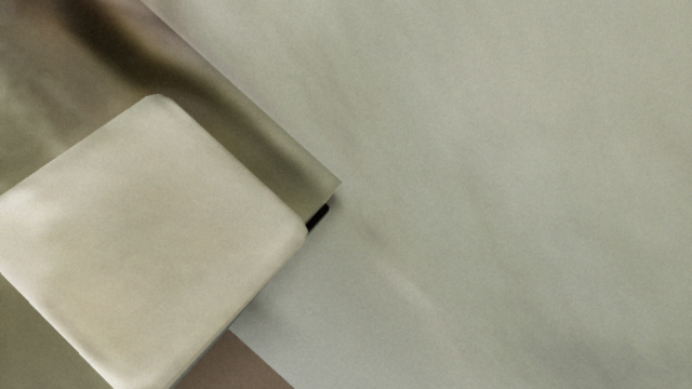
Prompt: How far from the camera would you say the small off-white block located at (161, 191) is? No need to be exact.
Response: 21 cm

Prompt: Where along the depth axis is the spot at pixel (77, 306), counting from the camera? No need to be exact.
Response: 18 cm

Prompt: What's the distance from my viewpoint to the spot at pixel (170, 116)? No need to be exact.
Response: 23 cm

